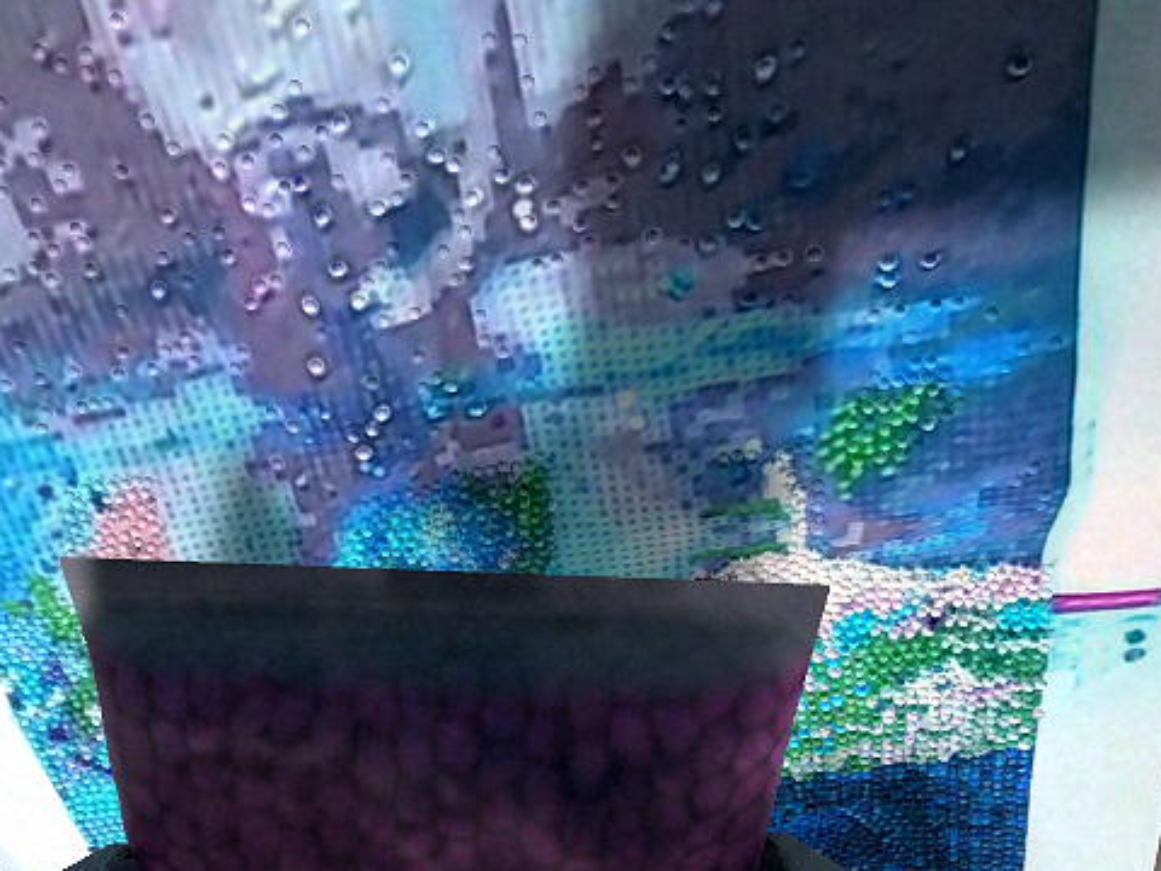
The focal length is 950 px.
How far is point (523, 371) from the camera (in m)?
0.180
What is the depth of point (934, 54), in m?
0.151
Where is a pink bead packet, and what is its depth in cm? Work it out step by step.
Position in the image: (530, 751)
Opposite edges: (119, 795), (768, 819)
Span in the image = √((768 - 119)² + (819 - 795)²) = 649 px
Actual span ≈ 4.0 cm
Depth = focal length × actual span / span in the image = 950 × 4.0 / 649 = 5.9 cm
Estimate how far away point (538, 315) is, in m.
0.175
